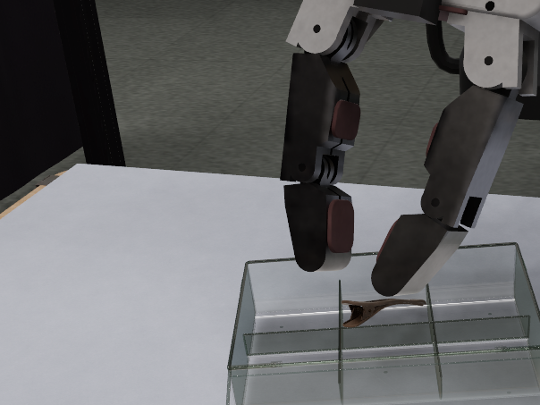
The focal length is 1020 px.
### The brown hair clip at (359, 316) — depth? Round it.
63 centimetres

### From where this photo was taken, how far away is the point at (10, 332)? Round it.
71 centimetres

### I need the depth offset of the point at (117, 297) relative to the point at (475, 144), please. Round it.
20 centimetres

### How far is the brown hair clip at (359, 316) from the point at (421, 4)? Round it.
20 centimetres

